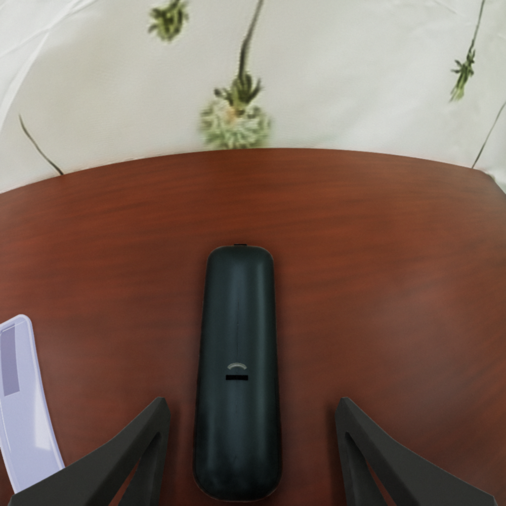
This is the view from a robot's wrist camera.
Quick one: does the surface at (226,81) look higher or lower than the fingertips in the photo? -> higher
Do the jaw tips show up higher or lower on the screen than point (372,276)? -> lower
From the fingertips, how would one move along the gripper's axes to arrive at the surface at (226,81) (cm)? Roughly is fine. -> 2 to the left / 17 up / 17 forward
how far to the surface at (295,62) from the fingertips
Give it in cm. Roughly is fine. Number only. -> 26
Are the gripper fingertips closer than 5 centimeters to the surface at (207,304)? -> no
